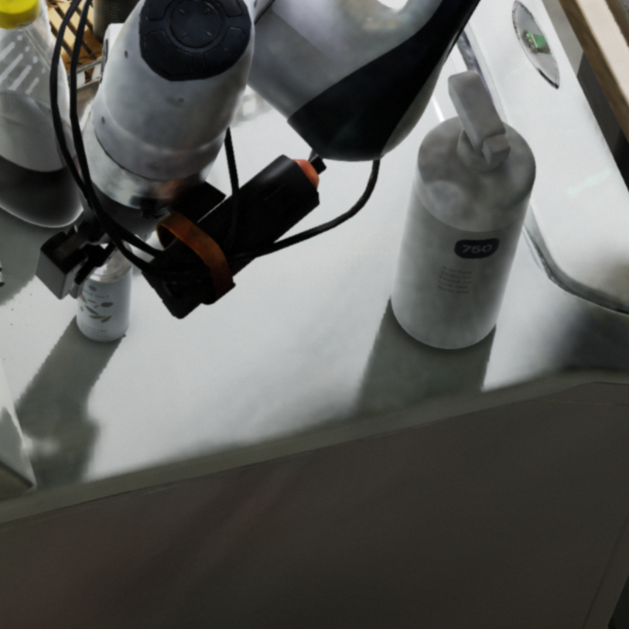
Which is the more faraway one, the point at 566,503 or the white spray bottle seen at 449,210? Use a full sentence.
Comparing how far the point at 566,503 and the white spray bottle seen at 449,210 are from the camera, the farther is the point at 566,503.
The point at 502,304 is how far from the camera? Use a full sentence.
The camera sees the point at 502,304 at a depth of 1.94 metres.
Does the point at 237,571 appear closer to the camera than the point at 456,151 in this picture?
No.
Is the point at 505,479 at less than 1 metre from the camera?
No.
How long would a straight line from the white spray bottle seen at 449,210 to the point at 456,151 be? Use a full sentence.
The distance separating the white spray bottle seen at 449,210 and the point at 456,151 is roughly 0.04 metres.
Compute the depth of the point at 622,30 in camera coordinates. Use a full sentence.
The point at 622,30 lies at roughly 2.27 metres from the camera.
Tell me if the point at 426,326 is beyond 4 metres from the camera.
No.
